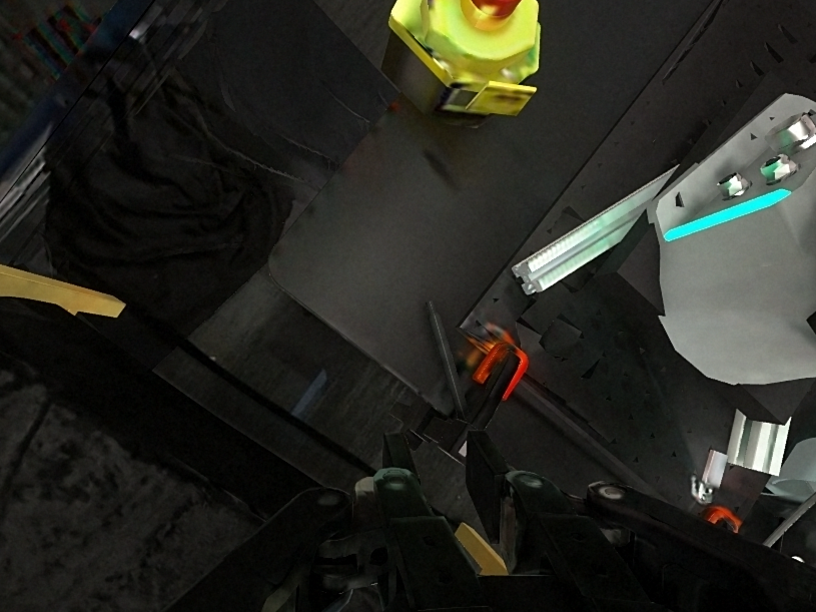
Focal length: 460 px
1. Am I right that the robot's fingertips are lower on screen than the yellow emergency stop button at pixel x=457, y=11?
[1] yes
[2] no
[1] yes
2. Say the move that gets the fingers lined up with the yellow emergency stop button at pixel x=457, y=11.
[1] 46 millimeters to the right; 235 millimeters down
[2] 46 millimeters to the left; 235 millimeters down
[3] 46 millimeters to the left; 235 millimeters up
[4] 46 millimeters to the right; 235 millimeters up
[4] 46 millimeters to the right; 235 millimeters up
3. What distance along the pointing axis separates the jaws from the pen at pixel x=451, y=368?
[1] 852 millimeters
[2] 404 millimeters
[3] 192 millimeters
[3] 192 millimeters
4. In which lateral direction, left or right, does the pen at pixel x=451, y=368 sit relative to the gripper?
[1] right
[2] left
[1] right
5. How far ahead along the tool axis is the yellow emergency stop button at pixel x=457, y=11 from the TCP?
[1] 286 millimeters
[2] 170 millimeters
[2] 170 millimeters
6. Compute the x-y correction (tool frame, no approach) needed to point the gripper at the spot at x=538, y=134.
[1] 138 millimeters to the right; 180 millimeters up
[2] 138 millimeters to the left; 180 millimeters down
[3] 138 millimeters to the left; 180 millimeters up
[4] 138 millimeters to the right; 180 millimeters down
[1] 138 millimeters to the right; 180 millimeters up
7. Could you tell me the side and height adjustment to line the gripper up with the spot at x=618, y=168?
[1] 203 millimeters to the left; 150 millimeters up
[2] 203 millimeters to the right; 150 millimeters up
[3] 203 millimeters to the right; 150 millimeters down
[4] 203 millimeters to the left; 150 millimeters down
[2] 203 millimeters to the right; 150 millimeters up
